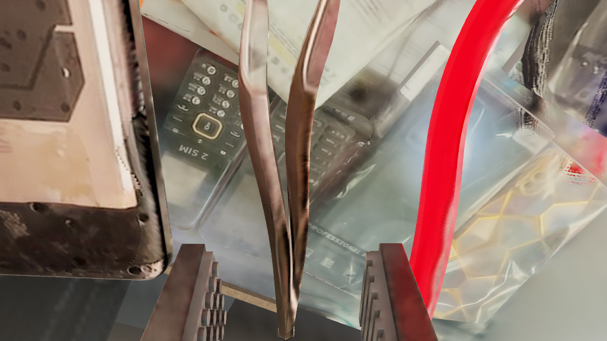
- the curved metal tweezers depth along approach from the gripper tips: 1.9 centimetres
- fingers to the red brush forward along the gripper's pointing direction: 1.5 centimetres
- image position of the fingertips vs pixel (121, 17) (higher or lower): lower
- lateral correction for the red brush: right
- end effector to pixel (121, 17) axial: 1.8 centimetres
